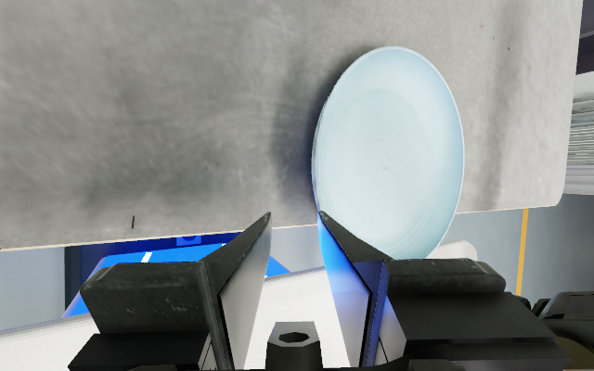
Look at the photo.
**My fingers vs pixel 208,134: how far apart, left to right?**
5.5 centimeters to the left

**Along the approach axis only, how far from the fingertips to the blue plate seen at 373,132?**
10.0 centimeters

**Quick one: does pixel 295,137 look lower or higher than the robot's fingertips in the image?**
higher

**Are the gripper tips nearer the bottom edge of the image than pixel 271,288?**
no

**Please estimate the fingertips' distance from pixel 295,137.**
7.2 centimeters

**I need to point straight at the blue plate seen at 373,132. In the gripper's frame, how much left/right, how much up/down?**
7.3 centimeters to the right, then 3.3 centimeters up

